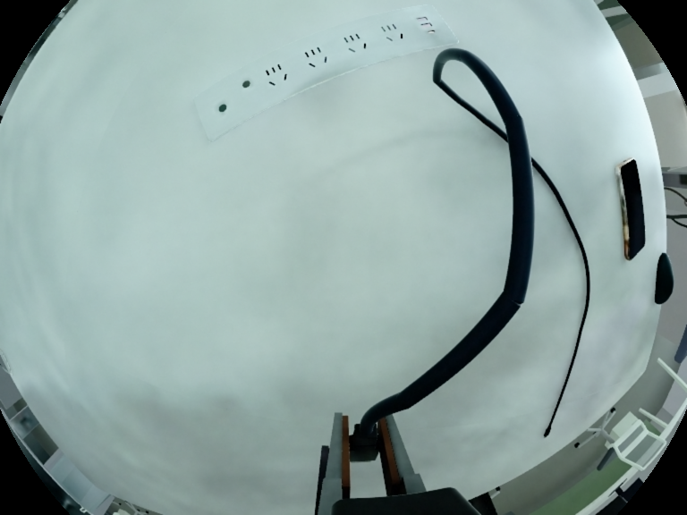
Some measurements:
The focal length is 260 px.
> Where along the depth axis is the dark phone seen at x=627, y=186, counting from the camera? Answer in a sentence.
I'd say 20.0 cm.
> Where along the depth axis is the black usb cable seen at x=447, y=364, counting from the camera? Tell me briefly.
Looks like 5.5 cm.
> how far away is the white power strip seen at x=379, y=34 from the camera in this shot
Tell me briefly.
18.7 cm, roughly.
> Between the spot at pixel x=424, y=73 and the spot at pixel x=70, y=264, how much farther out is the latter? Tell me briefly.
Around 4.3 cm deeper.
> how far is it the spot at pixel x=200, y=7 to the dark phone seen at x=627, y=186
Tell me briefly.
Looks like 62.2 cm.
